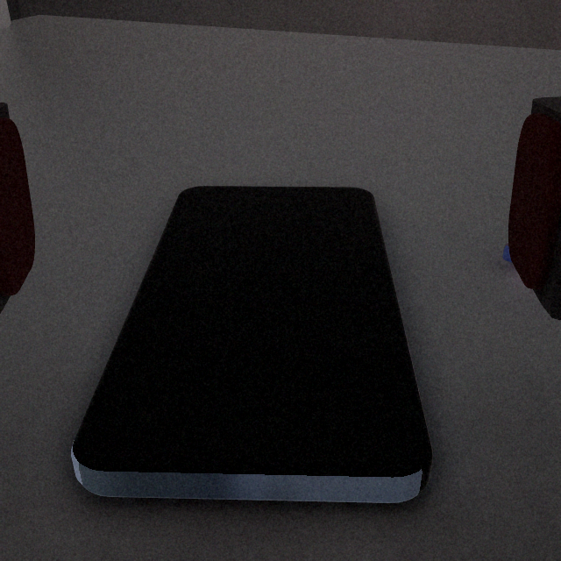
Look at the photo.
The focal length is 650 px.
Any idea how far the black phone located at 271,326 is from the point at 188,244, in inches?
~2.3 in
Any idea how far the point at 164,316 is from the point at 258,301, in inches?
~1.1 in
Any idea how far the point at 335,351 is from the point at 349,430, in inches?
~1.2 in
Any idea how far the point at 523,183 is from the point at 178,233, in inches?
~5.4 in
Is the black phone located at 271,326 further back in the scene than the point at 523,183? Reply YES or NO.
YES
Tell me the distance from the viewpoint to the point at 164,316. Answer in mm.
About 190 mm.
